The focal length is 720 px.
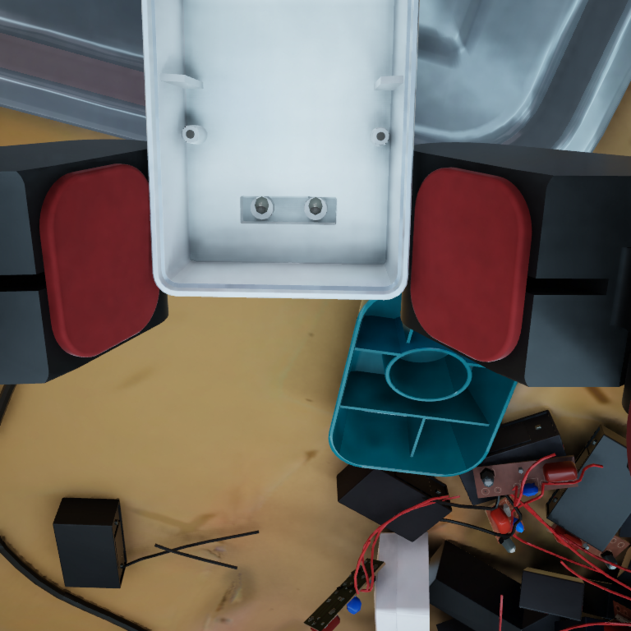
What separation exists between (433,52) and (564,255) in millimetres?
143

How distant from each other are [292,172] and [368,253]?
26 millimetres

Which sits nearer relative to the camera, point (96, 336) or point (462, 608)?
point (96, 336)

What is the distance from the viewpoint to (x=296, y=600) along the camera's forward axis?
0.403m

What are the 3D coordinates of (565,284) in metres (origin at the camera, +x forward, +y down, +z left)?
(0.129, -0.006, -0.045)

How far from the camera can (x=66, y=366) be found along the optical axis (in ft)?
0.434

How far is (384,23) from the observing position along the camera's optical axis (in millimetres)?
156

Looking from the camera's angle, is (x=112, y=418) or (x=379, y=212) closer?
(x=379, y=212)

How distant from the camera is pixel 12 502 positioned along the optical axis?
1.173ft

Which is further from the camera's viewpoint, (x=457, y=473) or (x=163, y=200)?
(x=457, y=473)

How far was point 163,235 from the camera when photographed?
0.483 ft

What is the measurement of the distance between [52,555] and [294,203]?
292mm

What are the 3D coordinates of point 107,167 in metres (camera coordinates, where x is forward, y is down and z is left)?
(0.132, -0.027, 0.038)

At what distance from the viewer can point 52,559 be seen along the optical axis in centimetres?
38.1

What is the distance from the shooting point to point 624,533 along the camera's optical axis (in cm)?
34.5

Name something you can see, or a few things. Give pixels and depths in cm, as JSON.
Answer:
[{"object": "black battery", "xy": [97, 559], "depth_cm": 35.5}, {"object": "black cord", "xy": [19, 563], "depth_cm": 37.6}]

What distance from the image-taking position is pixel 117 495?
356 mm

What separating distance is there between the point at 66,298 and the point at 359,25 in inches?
3.39
